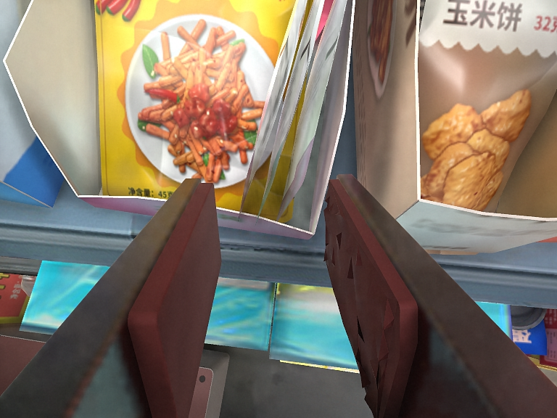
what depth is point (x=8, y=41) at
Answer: around 0.157 m
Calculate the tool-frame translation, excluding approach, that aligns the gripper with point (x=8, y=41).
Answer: left by 0.124 m, up by 0.044 m
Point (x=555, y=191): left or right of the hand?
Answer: right
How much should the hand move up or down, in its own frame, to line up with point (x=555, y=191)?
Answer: down by 0.024 m
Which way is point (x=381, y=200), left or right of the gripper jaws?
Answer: right
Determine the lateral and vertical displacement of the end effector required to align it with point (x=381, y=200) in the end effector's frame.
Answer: right by 0.055 m, down by 0.027 m
